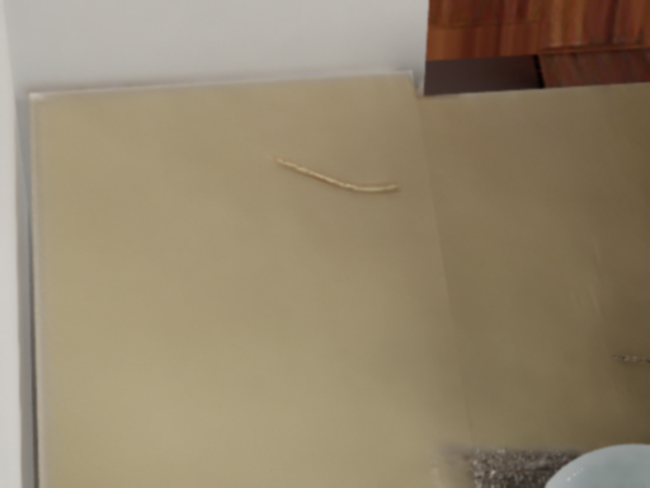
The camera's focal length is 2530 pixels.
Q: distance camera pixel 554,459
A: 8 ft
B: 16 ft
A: A
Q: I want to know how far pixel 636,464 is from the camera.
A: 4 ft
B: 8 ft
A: B
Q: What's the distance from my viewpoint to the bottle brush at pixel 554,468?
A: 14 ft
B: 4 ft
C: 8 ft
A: C
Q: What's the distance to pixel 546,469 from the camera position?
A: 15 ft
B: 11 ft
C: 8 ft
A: C
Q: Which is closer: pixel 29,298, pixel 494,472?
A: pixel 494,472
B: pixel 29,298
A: A
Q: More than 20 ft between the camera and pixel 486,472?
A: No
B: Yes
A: A
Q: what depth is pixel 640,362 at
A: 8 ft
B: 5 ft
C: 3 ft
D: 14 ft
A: A
